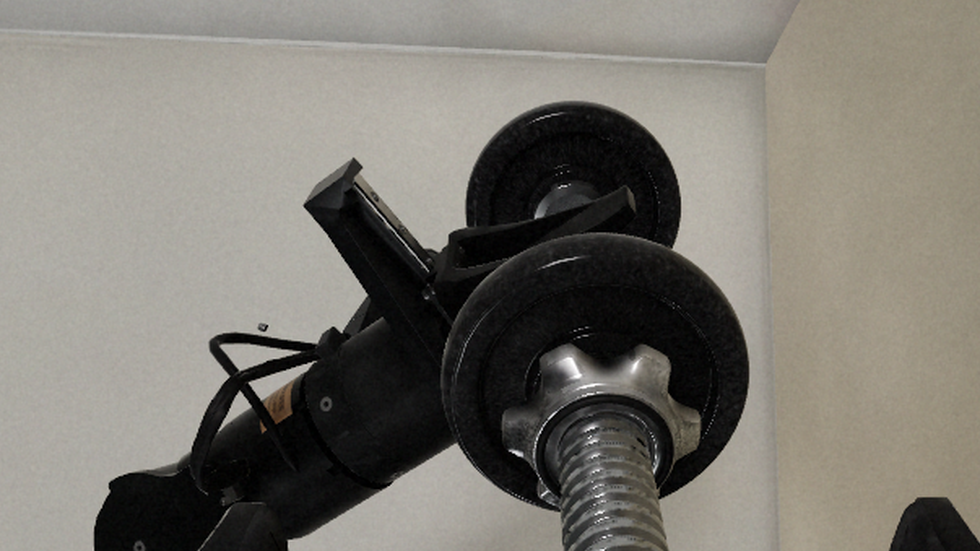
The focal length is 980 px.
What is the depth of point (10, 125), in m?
0.996
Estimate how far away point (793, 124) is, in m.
0.971
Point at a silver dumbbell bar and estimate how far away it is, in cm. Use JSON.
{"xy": [603, 490], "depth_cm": 22.8}
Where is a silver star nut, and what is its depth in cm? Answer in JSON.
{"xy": [665, 420], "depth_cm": 25.9}
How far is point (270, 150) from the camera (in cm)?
101.8
